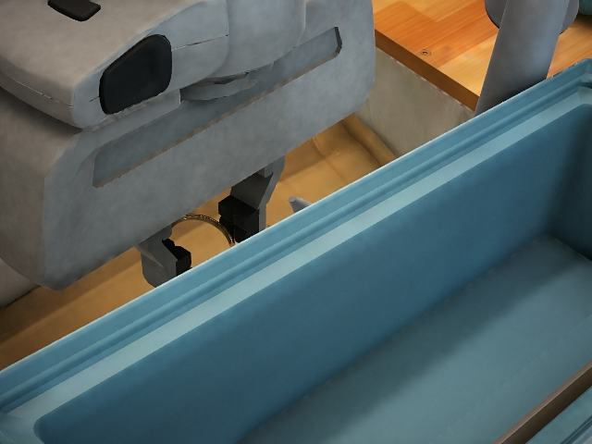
I wonder if point (484, 428) is further away from the camera than the metal hook at (194, 216). Reply YES or NO.
=> NO
Along the viewing direction, how far away is point (545, 316)? Measure in centimeters.
=> 39.6 cm
What depth does the camera see point (344, 249) at? Measure in centimeters.
=> 32.2 cm
